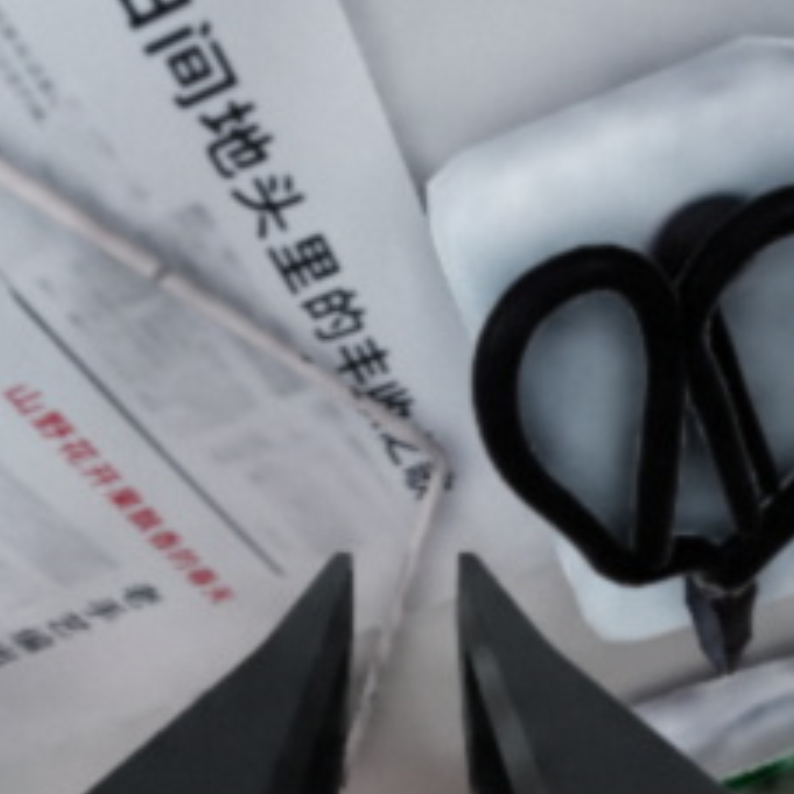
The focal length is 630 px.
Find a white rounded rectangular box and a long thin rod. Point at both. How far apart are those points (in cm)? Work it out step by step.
White rounded rectangular box: at (725, 141), depth ≈ 10.5 cm
Long thin rod: at (8, 176), depth ≈ 11.6 cm
Gap in the image plane ≈ 12.5 cm
Depth gap = 11.6 − 10.5 = 1.1 cm
Distance = √(gap in the image plane² + depth gap²) = √(12.5² + 1.1²) = 12.5 cm
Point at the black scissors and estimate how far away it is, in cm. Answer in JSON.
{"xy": [715, 585], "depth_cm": 15.5}
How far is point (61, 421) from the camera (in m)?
0.151
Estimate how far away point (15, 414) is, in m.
0.149
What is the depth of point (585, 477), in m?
0.143
